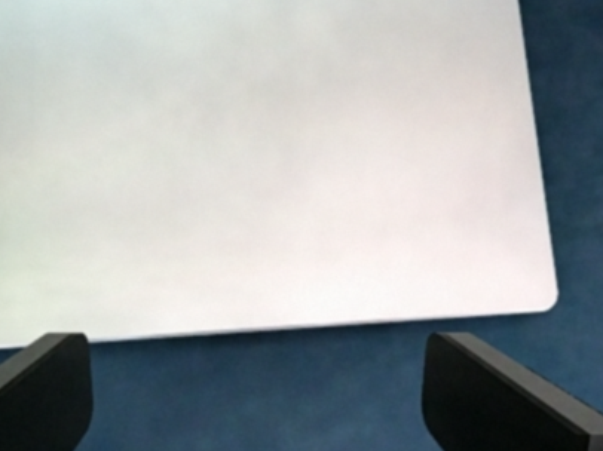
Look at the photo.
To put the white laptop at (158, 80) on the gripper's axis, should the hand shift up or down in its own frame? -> Up
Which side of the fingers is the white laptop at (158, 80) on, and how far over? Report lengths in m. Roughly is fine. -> 0.05 m left
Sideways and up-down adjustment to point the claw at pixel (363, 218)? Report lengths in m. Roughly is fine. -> 0.06 m right, then 0.03 m up
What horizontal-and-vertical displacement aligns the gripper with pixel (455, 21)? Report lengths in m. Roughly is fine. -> 0.11 m right, then 0.13 m up
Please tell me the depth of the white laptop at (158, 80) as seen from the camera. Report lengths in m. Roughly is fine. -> About 0.20 m
